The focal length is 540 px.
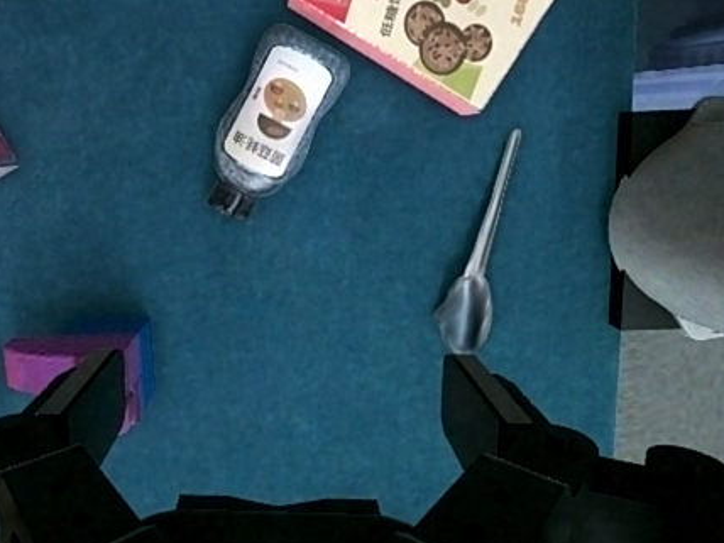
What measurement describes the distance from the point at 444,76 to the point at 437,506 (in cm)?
35.0

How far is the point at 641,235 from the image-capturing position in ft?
1.425

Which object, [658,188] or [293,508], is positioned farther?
[658,188]

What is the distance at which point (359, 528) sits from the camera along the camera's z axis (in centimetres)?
8.2

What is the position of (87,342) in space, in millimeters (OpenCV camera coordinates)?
(-203, 51, 368)

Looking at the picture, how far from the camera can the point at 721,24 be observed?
487mm

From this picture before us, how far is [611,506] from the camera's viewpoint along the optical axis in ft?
0.340

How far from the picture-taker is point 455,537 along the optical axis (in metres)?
0.074

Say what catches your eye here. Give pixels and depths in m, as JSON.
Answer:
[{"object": "silver spoon", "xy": [452, 318], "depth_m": 0.456}, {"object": "dark sauce bottle", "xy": [290, 78], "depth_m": 0.359}, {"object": "purple toy block", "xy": [139, 405], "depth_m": 0.390}]

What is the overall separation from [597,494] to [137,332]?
0.356 metres

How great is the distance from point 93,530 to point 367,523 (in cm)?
3.8

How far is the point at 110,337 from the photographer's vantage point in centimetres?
37.8

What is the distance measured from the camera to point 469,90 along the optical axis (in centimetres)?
38.7

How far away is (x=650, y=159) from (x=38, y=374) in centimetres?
47.4

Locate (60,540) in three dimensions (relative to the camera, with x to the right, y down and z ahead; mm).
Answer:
(-38, 33, 64)

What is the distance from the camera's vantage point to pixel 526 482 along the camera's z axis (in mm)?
86
